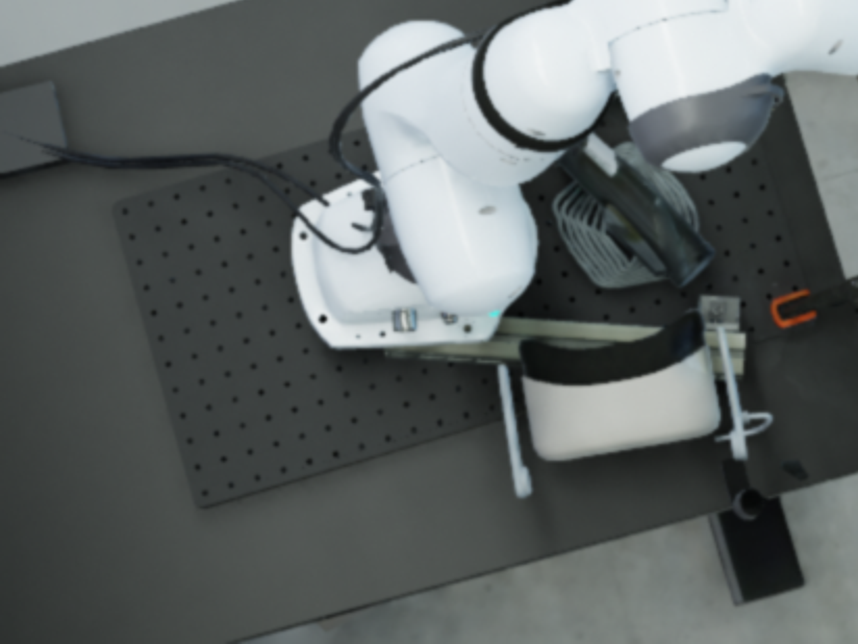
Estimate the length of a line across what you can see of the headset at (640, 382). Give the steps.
Physical size ≈ 16.9 cm
Edge pixels: (527, 402), (711, 370)
Size in pixels = √((711 - 527)² + (402 - 370)²) = 187 px
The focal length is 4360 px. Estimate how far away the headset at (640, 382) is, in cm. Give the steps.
Distance = focal length × physical size / size in pixels = 4360 × 16.9 / 187 = 394.0 cm
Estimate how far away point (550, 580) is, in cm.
474.1
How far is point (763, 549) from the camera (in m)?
4.714
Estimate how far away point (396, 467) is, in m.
4.031
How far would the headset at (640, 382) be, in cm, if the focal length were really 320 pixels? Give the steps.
Distance = focal length × physical size / size in pixels = 320 × 16.9 / 187 = 28.9 cm
